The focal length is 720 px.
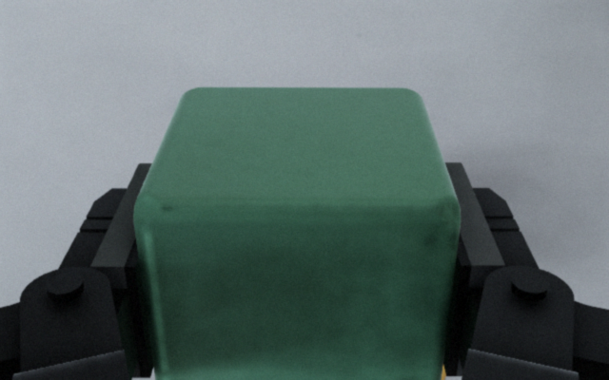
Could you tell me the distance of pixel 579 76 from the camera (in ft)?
0.90

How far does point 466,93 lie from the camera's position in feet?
0.92

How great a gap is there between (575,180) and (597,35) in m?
0.06

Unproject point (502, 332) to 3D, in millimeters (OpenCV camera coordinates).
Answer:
(25, 18, 92)

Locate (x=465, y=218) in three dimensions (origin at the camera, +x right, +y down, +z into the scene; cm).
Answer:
(2.7, 0.5, 11.9)

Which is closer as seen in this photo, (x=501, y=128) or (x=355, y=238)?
(x=355, y=238)

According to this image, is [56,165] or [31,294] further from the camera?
[56,165]

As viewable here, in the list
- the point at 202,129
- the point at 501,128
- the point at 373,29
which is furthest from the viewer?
the point at 501,128

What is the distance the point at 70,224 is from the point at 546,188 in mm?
202

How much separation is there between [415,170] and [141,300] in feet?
0.15

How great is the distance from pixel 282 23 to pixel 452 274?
0.578 ft

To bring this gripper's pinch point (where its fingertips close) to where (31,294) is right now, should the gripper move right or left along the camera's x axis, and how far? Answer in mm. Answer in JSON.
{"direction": "left", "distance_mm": 37}

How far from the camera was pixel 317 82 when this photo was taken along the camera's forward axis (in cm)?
27.7

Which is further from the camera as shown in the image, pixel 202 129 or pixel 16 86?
pixel 16 86

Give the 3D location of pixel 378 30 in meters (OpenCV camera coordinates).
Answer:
(0.027, -0.059, 0.267)

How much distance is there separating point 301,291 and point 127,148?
19.8cm

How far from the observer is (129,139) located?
289 mm

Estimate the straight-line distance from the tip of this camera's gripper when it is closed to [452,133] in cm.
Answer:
16.1

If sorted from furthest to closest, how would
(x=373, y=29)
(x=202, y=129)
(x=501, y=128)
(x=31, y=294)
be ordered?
(x=501, y=128) → (x=373, y=29) → (x=202, y=129) → (x=31, y=294)

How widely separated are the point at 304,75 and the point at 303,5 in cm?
2.7

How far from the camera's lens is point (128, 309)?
109mm

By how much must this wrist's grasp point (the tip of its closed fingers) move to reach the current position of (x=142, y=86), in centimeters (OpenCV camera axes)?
(-6.2, -4.5, 13.7)

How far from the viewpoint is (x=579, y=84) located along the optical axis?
277mm

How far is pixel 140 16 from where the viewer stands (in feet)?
0.87

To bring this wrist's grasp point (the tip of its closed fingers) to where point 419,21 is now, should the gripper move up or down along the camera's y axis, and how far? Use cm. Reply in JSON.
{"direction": "up", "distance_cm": 6.7}

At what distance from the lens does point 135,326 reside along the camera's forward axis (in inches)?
4.41

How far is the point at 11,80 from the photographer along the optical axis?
27.6cm
